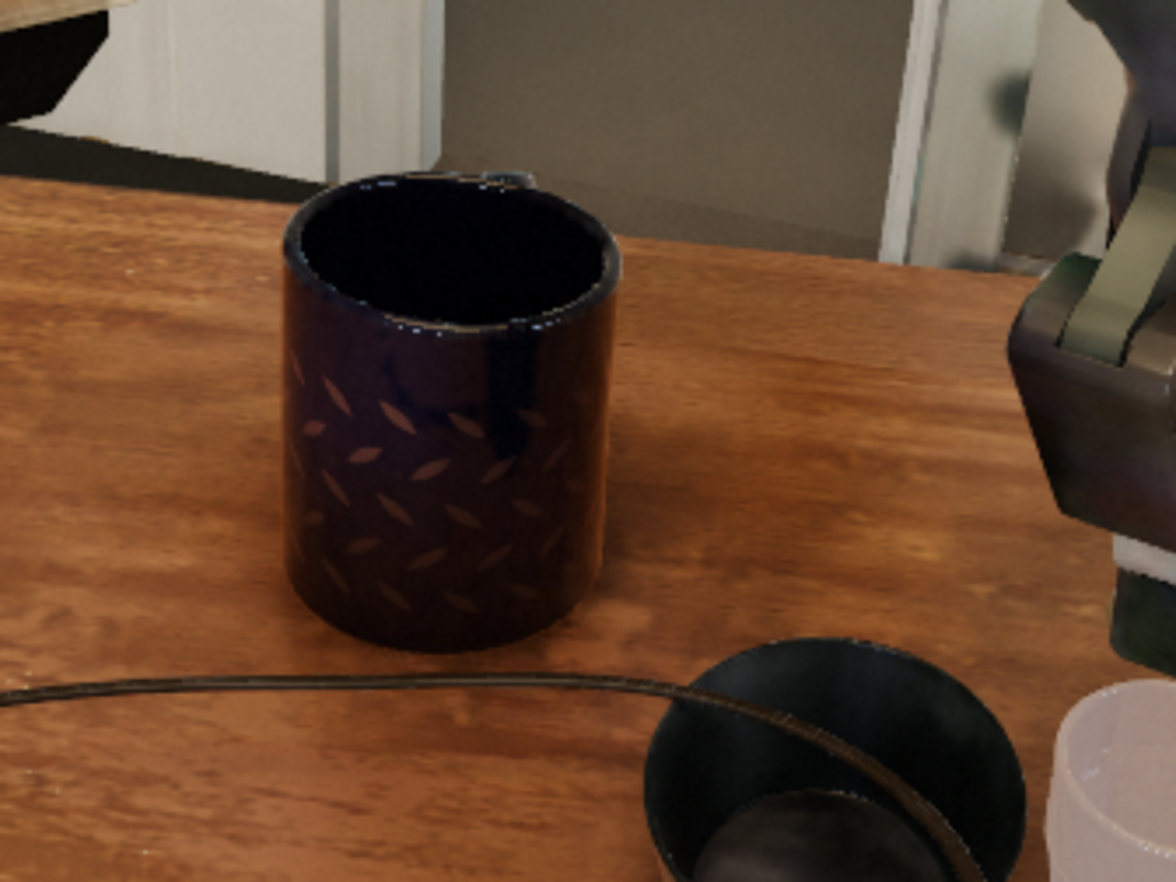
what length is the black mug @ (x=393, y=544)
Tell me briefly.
It comes to about 0.122m.
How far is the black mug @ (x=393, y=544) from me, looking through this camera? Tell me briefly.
0.529m.
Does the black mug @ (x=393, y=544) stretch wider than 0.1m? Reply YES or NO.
NO
